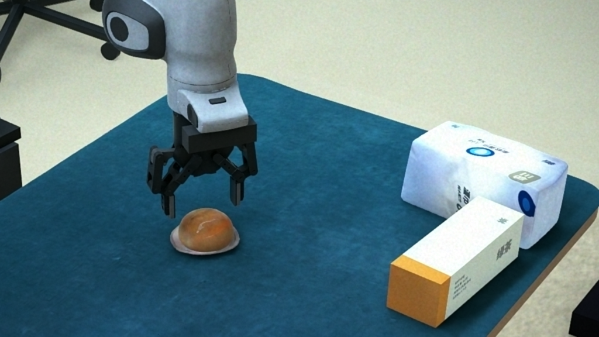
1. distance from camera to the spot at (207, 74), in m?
1.55 m
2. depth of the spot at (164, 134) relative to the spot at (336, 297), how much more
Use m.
0.35 m
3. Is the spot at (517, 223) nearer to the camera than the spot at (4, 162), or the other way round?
The spot at (517, 223)
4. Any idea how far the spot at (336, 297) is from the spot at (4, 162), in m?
0.61 m
